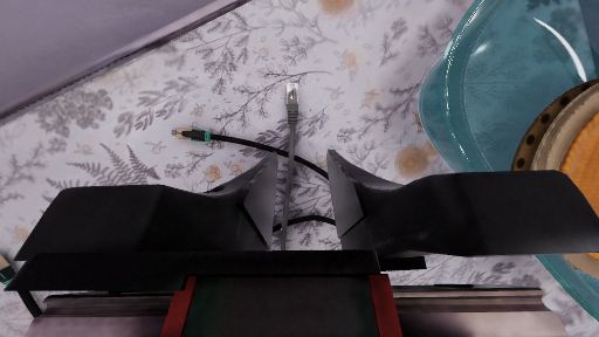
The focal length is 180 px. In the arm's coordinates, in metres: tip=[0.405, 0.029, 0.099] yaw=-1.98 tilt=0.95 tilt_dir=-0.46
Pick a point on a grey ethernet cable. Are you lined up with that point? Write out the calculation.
Grey ethernet cable: at (291, 150)
Spot straight below the gripper: (297, 146)
Error right in the picture ≈ -0.007 m
Error up in the picture ≈ -0.004 m
Picture right, in the arm's axes = (cos(yaw), sin(yaw)) = (cos(-1.98), sin(-1.98)) = (-0.398, -0.917)
Picture up, in the arm's axes = (-sin(yaw), cos(yaw)) = (0.917, -0.398)
Move = error right × picture right + error up × picture up = -0.007 × (-0.398, -0.917) + (-0.004) × (0.917, -0.398) = (-0.001, 0.008) m
Goal = tip + move = (0.405, 0.029) + (-0.001, 0.008) = (0.404, 0.037) m
Distance to move = √((-0.001)² + 0.008²) = 0.008 m
Lined up (within 0.02 m)? 0.008 < 0.02, so yes
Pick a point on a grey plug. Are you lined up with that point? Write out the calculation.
Grey plug: at (294, 101)
Spot straight below the gripper: (297, 146)
Error right in the picture ≈ -0.002 m
Error up in the picture ≈ 0.047 m
Picture right, in the arm's axes = (cos(yaw), sin(yaw)) = (cos(-1.98), sin(-1.98)) = (-0.398, -0.917)
Picture up, in the arm's axes = (-sin(yaw), cos(yaw)) = (0.917, -0.398)
Move = error right × picture right + error up × picture up = -0.002 × (-0.398, -0.917) + 0.047 × (0.917, -0.398) = (0.044, -0.017) m
Goal = tip + move = (0.405, 0.029) + (0.044, -0.017) = (0.449, 0.012) m
Distance to move = √(0.044² + (-0.017)²) = 0.047 m
Lined up (within 0.02 m)? 0.047 ≥ 0.02, so no
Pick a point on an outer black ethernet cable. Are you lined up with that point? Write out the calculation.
Outer black ethernet cable: at (220, 138)
Spot straight below the gripper: (297, 146)
Error right in the picture ≈ -0.084 m
Error up in the picture ≈ 0.012 m
Picture right, in the arm's axes = (cos(yaw), sin(yaw)) = (cos(-1.98), sin(-1.98)) = (-0.398, -0.917)
Picture up, in the arm's axes = (-sin(yaw), cos(yaw)) = (0.917, -0.398)
Move = error right × picture right + error up × picture up = -0.084 × (-0.398, -0.917) + 0.012 × (0.917, -0.398) = (0.044, 0.072) m
Goal = tip + move = (0.405, 0.029) + (0.044, 0.072) = (0.449, 0.101) m
Distance to move = √(0.044² + 0.072²) = 0.084 m
Lined up (within 0.02 m)? 0.084 ≥ 0.02, so no
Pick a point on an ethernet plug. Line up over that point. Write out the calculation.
Ethernet plug: at (198, 137)
Spot straight below the gripper: (297, 146)
Error right in the picture ≈ -0.105 m
Error up in the picture ≈ 0.014 m
Picture right, in the arm's axes = (cos(yaw), sin(yaw)) = (cos(-1.98), sin(-1.98)) = (-0.398, -0.917)
Picture up, in the arm's axes = (-sin(yaw), cos(yaw)) = (0.917, -0.398)
Move = error right × picture right + error up × picture up = -0.105 × (-0.398, -0.917) + 0.014 × (0.917, -0.398) = (0.055, 0.091) m
Goal = tip + move = (0.405, 0.029) + (0.055, 0.091) = (0.460, 0.120) m
Distance to move = √(0.055² + 0.091²) = 0.106 m
Lined up already (within 0.02 m)? 0.106 ≥ 0.02, so no
